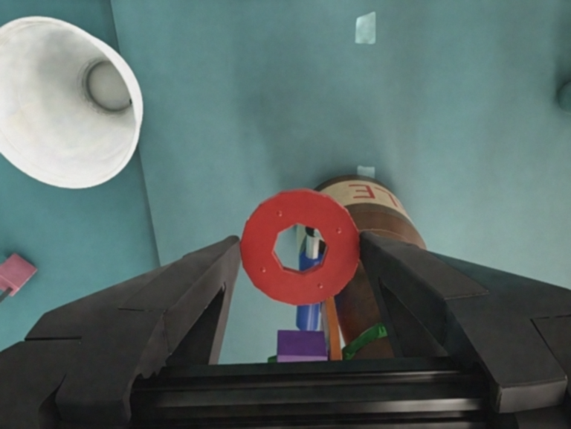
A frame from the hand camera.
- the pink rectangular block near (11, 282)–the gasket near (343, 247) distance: 26.2 centimetres
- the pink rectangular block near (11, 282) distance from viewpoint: 31.3 centimetres
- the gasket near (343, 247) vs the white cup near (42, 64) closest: the gasket
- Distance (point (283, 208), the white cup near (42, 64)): 17.8 centimetres
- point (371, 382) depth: 8.8 centimetres
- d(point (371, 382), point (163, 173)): 25.1 centimetres
